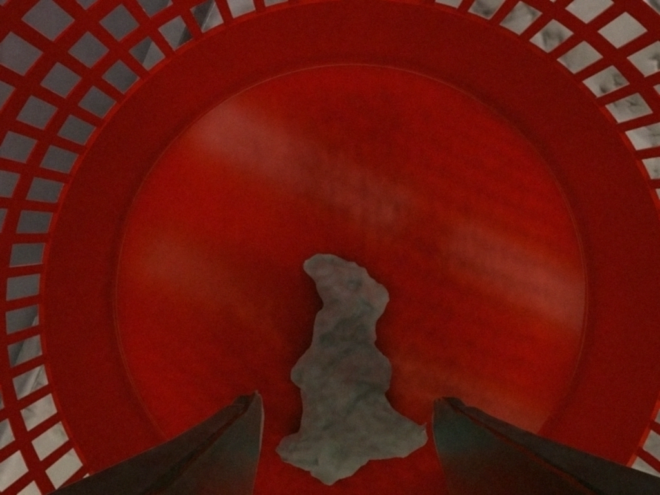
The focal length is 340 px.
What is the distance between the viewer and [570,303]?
4.80 inches

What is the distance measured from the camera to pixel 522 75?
99 mm

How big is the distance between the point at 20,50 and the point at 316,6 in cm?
10.1

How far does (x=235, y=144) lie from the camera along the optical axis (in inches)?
4.65

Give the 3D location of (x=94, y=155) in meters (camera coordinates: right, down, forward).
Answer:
(-0.067, -0.026, 0.097)

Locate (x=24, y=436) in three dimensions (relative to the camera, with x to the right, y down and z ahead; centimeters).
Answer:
(-8.2, 5.1, 9.0)

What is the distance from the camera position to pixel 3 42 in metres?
0.11

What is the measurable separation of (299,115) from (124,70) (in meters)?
0.10

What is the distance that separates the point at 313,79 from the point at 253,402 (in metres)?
0.10

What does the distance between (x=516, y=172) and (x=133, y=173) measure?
0.13m

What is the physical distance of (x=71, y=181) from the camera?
0.10 metres

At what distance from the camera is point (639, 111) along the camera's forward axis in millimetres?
120

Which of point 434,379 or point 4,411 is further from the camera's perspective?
point 434,379

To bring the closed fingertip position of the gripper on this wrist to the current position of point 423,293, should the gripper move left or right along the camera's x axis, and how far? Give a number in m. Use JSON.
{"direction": "right", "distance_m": 0.027}

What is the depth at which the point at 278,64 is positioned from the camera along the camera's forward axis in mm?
113

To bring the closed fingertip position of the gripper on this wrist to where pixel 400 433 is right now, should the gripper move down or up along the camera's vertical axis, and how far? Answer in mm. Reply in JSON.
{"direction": "down", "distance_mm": 19}

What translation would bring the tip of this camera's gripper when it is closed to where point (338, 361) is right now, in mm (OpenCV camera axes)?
(-4, -2, 13)

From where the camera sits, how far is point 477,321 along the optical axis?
0.12 m

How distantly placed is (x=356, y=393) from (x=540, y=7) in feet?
0.37

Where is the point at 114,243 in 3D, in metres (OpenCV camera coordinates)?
(-0.077, -0.001, 0.120)

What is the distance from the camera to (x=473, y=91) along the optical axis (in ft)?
0.38

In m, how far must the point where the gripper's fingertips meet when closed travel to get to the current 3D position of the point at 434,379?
0.05

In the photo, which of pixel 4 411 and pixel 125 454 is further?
pixel 125 454

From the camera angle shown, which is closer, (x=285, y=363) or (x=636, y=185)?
(x=636, y=185)

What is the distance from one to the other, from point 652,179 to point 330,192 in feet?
0.30
